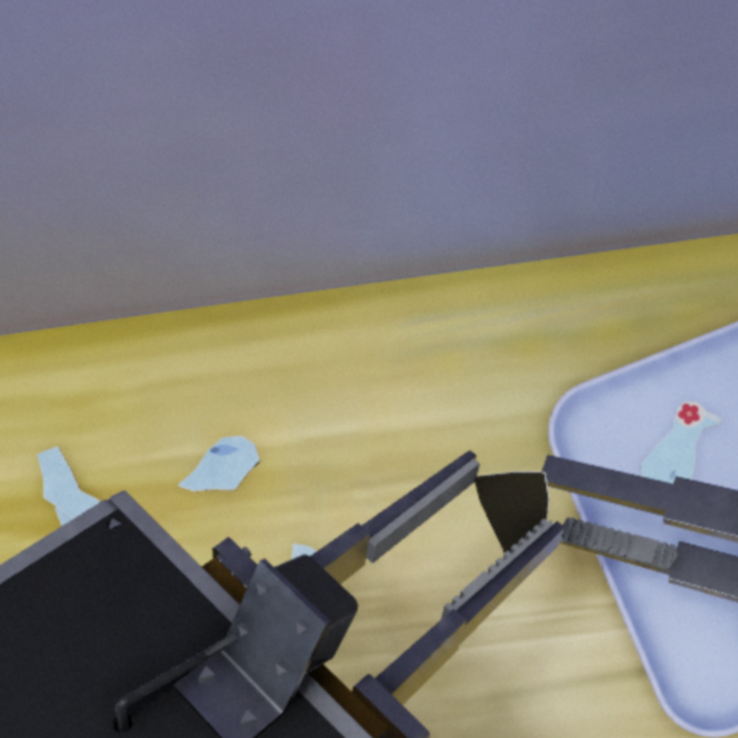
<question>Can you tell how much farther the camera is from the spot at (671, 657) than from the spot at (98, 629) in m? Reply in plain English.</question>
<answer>The spot at (671, 657) is 0.282 meters farther back.</answer>
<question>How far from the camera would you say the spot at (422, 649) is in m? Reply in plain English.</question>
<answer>Approximately 0.339 meters.</answer>
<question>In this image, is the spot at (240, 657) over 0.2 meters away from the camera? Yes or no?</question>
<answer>yes</answer>
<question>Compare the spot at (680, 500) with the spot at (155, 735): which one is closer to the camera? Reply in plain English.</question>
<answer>I'd say the spot at (155, 735).</answer>
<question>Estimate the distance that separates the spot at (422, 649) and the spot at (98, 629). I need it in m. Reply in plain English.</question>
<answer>My estimate is 0.097 meters.</answer>
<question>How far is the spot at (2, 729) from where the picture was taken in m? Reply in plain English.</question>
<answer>Its depth is about 0.301 meters.</answer>
